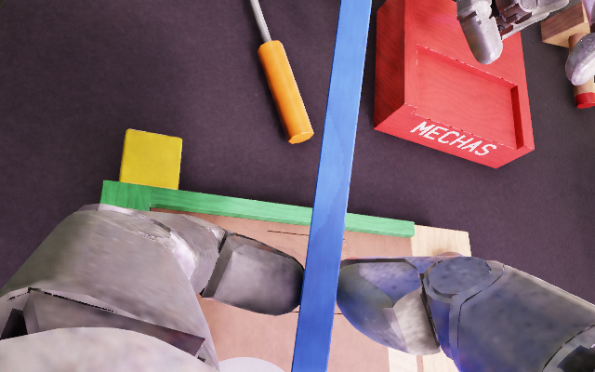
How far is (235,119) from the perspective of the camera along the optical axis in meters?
0.35

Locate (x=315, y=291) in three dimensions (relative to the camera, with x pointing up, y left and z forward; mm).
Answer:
(-21, -4, 97)

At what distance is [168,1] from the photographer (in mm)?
365

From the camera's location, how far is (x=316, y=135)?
14.91 inches

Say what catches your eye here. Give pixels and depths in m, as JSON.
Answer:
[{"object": "backboard", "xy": [333, 200], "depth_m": 0.100}]

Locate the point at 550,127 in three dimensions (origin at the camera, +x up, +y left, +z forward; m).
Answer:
(0.060, -0.264, 0.505)

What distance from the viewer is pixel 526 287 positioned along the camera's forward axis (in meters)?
0.08

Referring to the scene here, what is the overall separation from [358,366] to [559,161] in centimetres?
33.3

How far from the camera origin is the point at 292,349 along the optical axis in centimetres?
27.7

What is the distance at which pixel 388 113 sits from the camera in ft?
1.27

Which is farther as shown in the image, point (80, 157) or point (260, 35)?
point (260, 35)

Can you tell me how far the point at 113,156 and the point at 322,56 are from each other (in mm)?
193

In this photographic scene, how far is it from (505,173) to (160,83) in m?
0.32

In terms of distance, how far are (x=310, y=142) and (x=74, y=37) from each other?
0.588 feet

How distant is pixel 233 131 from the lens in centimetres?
35.0

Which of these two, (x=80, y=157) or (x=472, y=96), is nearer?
(x=80, y=157)

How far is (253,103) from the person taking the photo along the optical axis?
0.36 metres
